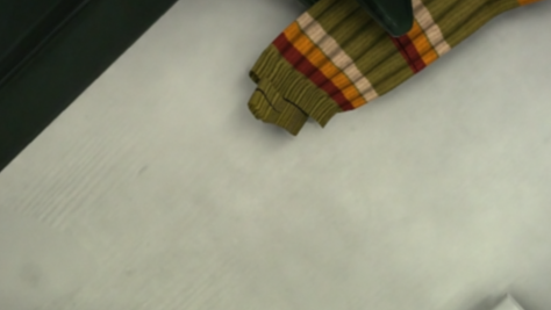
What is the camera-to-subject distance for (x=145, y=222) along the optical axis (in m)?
0.45

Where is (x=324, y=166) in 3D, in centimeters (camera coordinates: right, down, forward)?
(2.7, 0.6, 44.6)

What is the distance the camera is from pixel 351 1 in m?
0.42

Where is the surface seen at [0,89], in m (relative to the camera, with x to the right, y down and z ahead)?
(-0.160, -0.038, 0.476)

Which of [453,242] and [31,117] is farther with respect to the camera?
[31,117]

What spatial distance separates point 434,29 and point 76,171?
21.0cm

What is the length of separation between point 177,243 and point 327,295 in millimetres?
87

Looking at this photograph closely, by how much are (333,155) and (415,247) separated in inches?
2.61

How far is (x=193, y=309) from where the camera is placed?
1.470 feet

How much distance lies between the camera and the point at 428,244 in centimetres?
43.9

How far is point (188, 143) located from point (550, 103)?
0.641 ft

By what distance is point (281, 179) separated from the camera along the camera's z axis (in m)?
0.45

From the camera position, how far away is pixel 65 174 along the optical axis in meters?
0.46

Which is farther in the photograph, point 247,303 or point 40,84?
point 40,84

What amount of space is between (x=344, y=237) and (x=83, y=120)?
159 millimetres

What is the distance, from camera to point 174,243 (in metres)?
0.45

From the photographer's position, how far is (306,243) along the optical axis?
44.5 cm

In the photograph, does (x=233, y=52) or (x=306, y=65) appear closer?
(x=306, y=65)

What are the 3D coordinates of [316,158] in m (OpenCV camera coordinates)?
(0.022, 0.002, 0.447)

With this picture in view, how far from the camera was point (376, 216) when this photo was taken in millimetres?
443

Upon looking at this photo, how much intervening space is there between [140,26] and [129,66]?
2.8 centimetres
